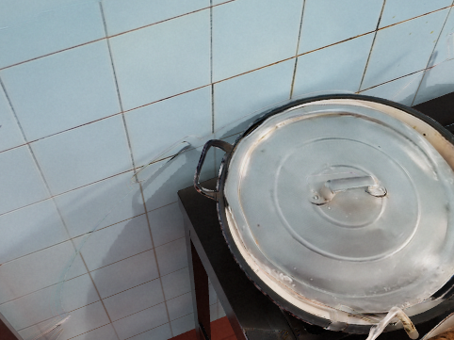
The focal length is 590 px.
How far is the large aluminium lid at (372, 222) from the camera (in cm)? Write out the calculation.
Actual size: about 39.0 cm
Endpoints: (245, 137), (451, 275)
Size in pixels = sqrt((451 - 245)^2 + (275 - 137)^2) = 248 px
Depth = focal length * actual size / size in pixels = 590 * 39.0 / 248 = 92.8 cm
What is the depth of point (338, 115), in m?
1.036
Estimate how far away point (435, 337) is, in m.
0.882
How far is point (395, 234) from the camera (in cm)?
91.3
